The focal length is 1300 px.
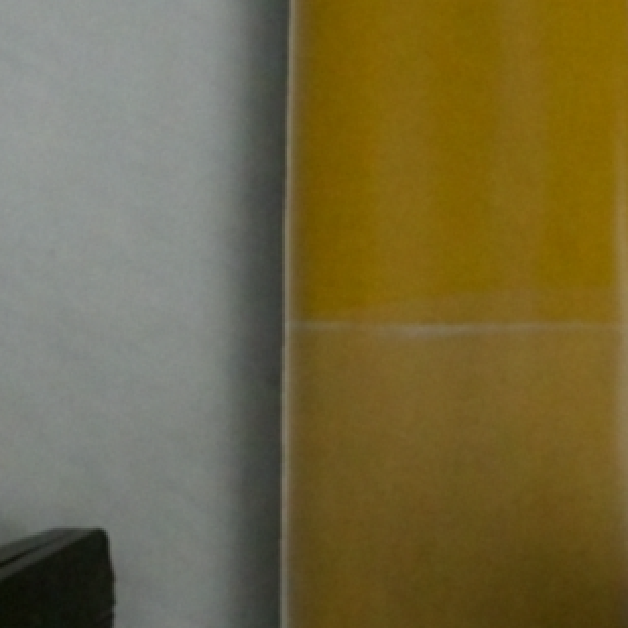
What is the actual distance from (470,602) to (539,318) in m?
0.032

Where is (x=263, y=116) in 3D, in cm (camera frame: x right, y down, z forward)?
(-0.7, -2.7, 18.4)

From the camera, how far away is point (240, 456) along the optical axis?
177mm

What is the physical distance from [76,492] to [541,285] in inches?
2.91

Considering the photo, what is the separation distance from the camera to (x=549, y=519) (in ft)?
0.451

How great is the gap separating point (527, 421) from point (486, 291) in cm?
1.5

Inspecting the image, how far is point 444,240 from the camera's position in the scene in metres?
0.147

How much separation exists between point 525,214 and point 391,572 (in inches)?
1.67

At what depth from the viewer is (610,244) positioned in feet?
0.460

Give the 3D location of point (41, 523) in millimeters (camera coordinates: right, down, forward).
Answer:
(-37, 28, 179)

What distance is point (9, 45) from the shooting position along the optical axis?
0.189 m

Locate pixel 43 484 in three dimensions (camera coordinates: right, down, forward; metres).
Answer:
(-0.037, 0.023, 0.180)

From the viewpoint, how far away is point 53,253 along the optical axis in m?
0.184

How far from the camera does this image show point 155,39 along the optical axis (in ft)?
0.613

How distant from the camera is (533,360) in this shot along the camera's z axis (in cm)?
14.0

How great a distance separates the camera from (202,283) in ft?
0.595
